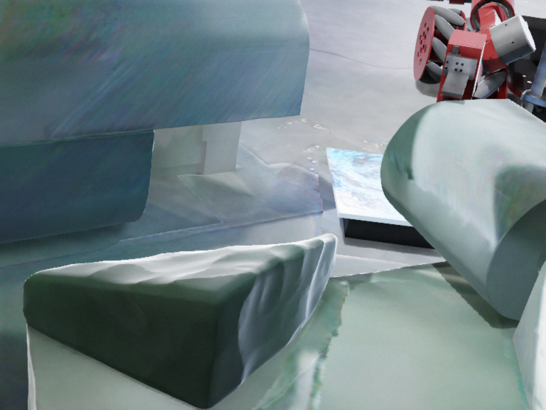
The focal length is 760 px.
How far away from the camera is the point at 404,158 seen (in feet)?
2.855

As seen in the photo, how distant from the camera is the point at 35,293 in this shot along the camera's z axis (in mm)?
647

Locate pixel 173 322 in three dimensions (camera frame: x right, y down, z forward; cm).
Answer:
(-7.6, 9.0, 58.3)

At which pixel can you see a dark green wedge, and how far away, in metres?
(155,302), 0.587 metres

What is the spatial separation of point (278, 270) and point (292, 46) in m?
0.477

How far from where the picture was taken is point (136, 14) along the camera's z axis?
906 millimetres

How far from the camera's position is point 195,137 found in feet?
3.959

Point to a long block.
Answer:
(63, 185)

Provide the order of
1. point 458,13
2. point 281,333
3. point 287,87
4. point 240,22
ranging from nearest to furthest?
point 281,333 < point 240,22 < point 287,87 < point 458,13

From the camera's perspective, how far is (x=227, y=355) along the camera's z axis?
1.953 ft

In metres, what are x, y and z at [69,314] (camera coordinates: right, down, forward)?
(-0.169, 0.091, 0.635)

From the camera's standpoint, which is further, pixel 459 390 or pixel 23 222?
pixel 23 222

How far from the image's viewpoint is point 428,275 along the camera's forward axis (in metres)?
0.848

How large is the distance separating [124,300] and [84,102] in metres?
0.362

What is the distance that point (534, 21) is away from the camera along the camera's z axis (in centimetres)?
157.1

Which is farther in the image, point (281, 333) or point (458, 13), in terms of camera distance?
point (458, 13)

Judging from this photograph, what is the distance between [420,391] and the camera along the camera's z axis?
0.673 m

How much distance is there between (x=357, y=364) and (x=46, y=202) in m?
0.446

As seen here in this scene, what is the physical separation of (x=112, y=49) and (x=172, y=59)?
0.077 metres
